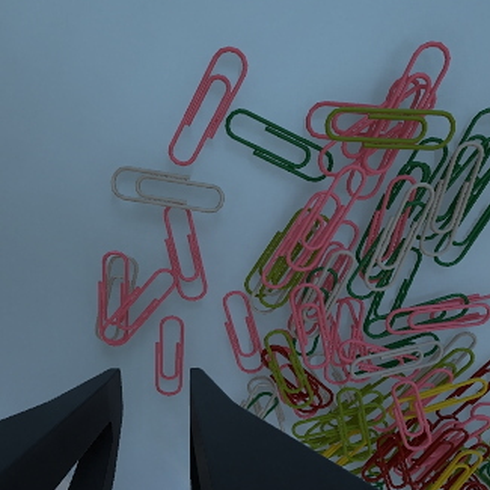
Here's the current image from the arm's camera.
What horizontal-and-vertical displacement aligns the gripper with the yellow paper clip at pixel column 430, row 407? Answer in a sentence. Adjust 80 mm right and 13 mm down.
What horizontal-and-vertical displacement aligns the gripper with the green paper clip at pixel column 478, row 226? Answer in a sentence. Adjust 83 mm right and 42 mm up.
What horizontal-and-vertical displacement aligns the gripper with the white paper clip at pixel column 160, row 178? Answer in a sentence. Adjust 2 mm right and 54 mm up.
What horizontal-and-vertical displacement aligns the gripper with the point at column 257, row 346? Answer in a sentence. Adjust 29 mm right and 5 mm up.
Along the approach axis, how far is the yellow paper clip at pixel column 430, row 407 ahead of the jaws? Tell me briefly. Still 9 mm.
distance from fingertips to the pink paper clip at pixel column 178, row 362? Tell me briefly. Looks like 16 mm.
